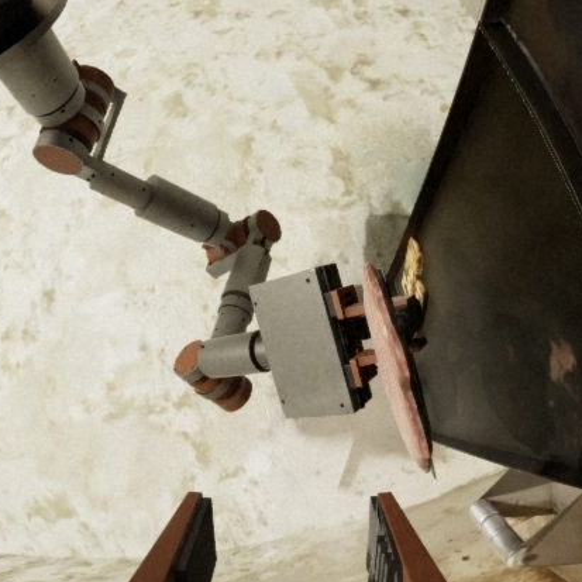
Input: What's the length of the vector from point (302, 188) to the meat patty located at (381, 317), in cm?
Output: 113.3
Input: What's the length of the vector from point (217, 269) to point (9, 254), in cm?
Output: 100.9
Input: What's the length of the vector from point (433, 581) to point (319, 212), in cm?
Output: 122.3
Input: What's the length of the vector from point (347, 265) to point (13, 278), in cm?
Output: 111.1
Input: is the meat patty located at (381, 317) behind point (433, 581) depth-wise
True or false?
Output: true
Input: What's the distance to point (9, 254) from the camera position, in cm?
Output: 132.4
